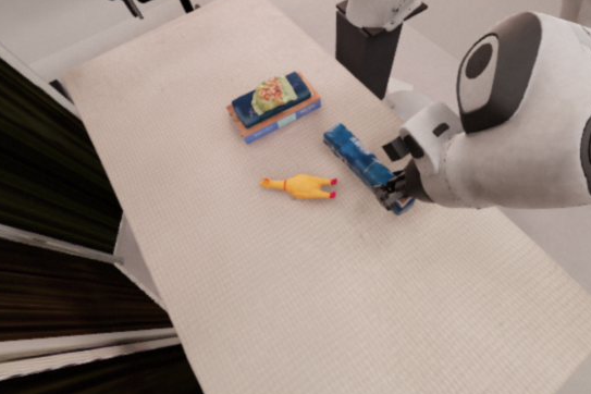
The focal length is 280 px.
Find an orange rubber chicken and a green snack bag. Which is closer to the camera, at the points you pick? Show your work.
Orange rubber chicken: at (299, 186), depth ≈ 55.0 cm
Green snack bag: at (272, 89), depth ≈ 60.8 cm
Depths: 55.0 < 60.8
Answer: orange rubber chicken
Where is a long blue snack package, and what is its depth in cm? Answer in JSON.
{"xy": [359, 157], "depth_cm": 53.7}
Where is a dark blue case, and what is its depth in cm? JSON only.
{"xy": [300, 90], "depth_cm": 63.4}
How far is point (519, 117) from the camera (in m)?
0.23
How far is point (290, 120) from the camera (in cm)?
65.5
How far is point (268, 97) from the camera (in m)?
0.60
